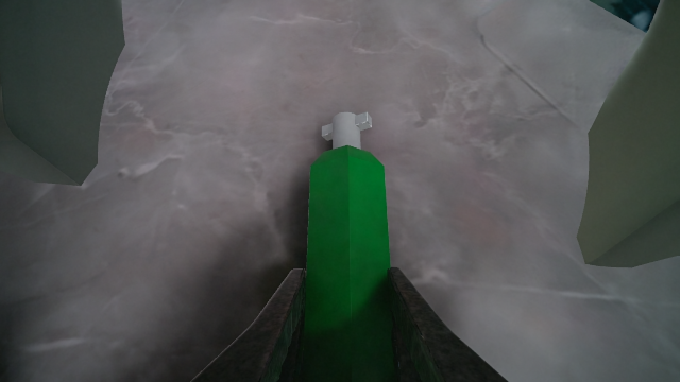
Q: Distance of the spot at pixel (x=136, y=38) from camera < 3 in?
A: No
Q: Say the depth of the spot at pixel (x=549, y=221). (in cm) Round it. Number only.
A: 13
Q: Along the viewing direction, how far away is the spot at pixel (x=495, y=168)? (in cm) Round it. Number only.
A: 14
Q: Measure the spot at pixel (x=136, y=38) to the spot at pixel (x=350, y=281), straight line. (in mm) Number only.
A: 179
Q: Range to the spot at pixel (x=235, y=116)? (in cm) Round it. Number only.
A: 15
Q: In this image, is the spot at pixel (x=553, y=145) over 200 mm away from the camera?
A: No
